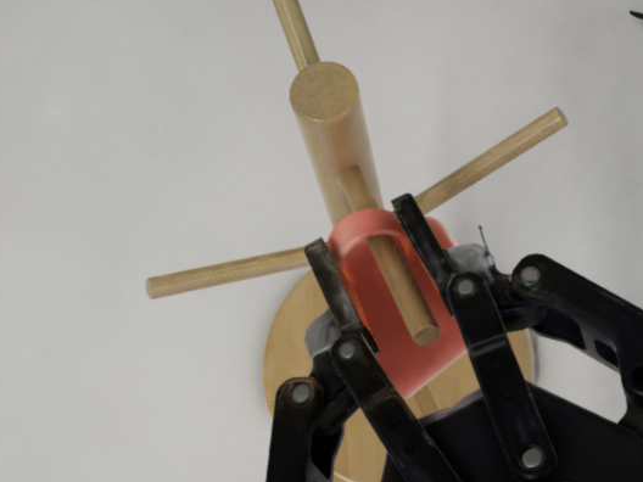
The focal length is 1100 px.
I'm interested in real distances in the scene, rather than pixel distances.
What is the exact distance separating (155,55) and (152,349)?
0.217 m

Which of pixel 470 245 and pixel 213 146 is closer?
pixel 470 245

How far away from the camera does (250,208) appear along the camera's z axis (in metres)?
0.729

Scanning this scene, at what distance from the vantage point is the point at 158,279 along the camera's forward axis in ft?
1.441

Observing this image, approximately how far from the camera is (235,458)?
67.0 centimetres

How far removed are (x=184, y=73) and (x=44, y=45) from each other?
4.35 inches

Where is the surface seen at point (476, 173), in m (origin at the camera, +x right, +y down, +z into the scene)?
(0.064, -0.028, 0.455)

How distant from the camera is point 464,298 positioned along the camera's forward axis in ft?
1.060

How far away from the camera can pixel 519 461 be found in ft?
0.946

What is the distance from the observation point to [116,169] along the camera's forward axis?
75.3 centimetres

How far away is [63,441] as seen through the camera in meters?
0.688

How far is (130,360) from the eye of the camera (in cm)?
70.2

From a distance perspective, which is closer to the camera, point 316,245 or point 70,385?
point 316,245

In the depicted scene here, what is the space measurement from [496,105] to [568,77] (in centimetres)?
5.1

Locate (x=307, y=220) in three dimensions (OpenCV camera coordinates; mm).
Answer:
(-9, -13, 721)

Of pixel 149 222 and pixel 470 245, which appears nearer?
pixel 470 245

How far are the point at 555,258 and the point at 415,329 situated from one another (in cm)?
37.6

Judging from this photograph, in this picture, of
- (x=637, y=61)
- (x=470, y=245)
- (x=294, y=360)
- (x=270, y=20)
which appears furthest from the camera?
(x=270, y=20)

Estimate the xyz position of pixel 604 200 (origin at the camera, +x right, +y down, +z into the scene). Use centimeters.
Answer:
(17.9, -2.6, 69.9)

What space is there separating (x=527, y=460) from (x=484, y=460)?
1.5cm

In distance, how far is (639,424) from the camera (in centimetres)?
29.7

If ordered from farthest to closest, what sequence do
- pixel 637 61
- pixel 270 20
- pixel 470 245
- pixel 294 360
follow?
1. pixel 270 20
2. pixel 637 61
3. pixel 294 360
4. pixel 470 245

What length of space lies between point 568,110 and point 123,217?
303mm
